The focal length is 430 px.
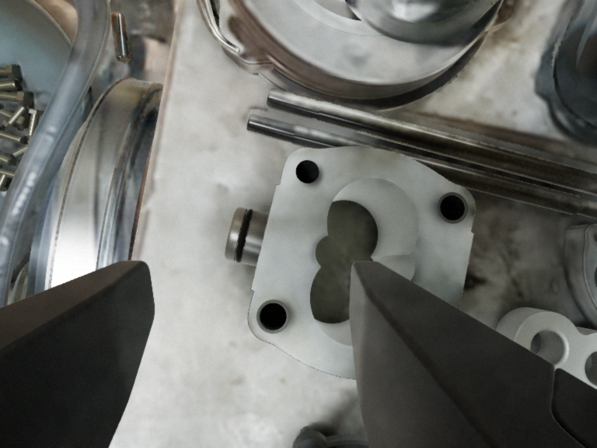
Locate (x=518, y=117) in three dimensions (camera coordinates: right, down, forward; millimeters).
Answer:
(142, -69, 275)

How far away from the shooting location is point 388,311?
0.153 feet

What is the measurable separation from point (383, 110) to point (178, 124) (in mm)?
125

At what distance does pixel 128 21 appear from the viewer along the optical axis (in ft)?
1.922

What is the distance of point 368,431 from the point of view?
0.181ft

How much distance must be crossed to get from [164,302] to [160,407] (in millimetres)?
58

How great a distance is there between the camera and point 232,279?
25.1cm

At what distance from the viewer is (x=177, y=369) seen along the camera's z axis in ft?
0.797

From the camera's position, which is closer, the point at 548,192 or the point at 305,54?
the point at 305,54

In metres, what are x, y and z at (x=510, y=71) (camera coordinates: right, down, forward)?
(0.138, -0.099, 0.278)

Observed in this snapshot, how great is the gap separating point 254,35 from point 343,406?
0.218 metres

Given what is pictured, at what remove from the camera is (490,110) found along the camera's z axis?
0.274 m

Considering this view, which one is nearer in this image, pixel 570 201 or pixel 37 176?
pixel 570 201

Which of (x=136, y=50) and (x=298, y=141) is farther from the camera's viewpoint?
(x=136, y=50)

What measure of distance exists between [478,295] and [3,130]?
0.634 metres

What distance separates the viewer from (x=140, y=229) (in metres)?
0.246

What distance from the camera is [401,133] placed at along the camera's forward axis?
25.6cm
